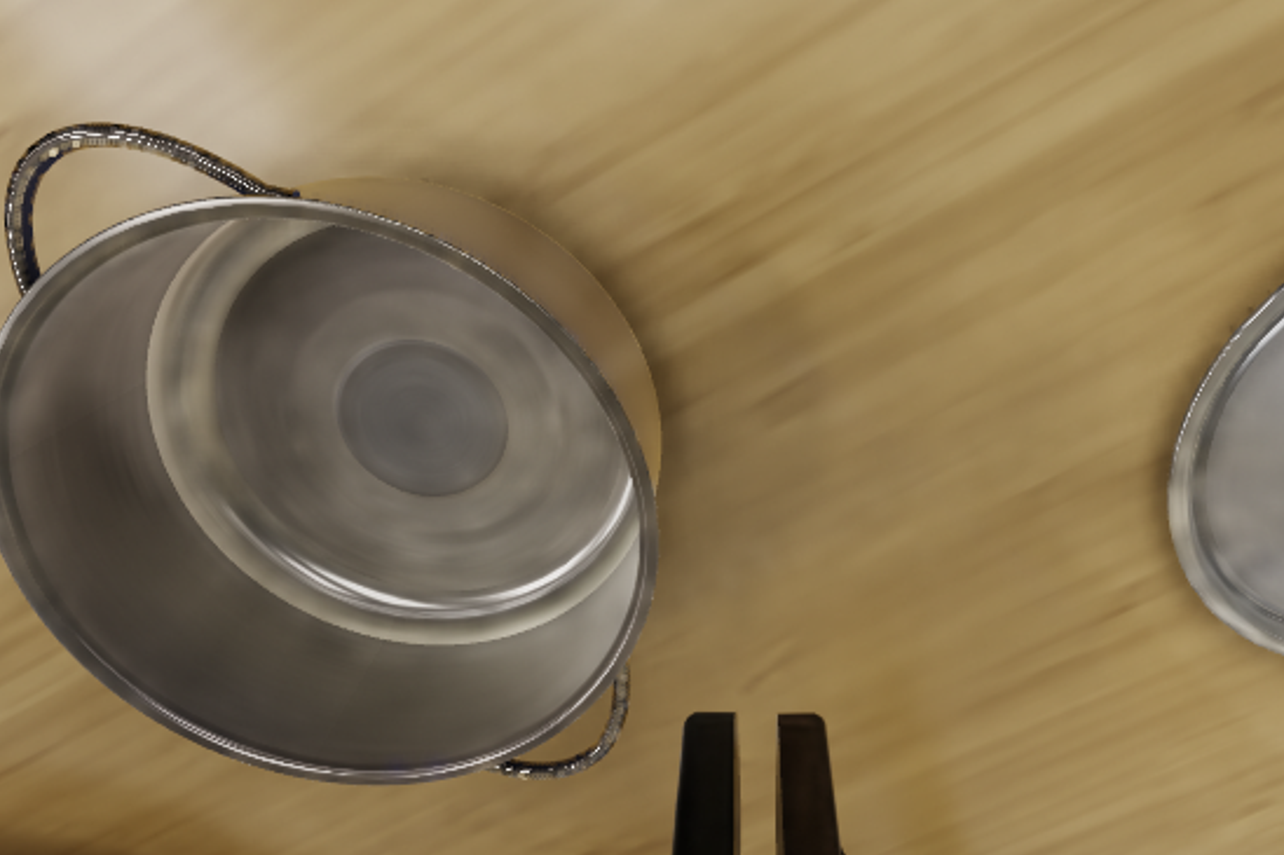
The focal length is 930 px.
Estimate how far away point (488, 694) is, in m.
0.212
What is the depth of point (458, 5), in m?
0.185
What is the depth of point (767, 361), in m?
0.217
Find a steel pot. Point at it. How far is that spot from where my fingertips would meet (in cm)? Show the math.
Where the fingertips would meet: pixel (759, 771), depth ~ 12.9 cm
Steel pot: pixel (366, 525), depth ~ 23.1 cm
Ahead = object depth - fingertip depth = 23.1 - 12.9 = 10.2 cm
Right of the fingertips ~ -9.9 cm
Down from the fingertips ~ -2.6 cm
Total distance = sqrt(ahead**2 + right**2 + down**2) = sqrt(10.2**2 + (-9.9)**2 + (-2.6)**2) = 14.5 cm
